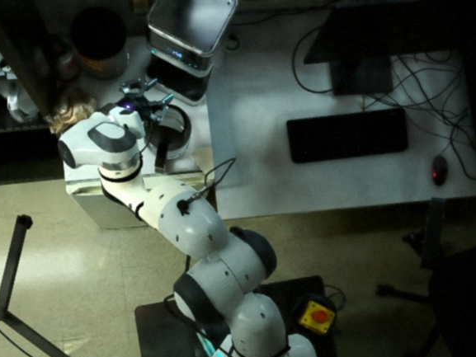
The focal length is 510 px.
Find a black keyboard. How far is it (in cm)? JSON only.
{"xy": [392, 132], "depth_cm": 187.1}
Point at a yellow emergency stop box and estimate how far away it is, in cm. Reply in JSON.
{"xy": [311, 312], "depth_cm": 154.7}
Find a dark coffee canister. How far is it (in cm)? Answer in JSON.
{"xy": [110, 73], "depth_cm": 161.9}
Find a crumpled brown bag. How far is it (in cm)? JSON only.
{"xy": [82, 102], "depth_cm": 159.2}
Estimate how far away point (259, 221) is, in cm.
252.7
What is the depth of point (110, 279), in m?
2.420
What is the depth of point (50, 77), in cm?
165.4
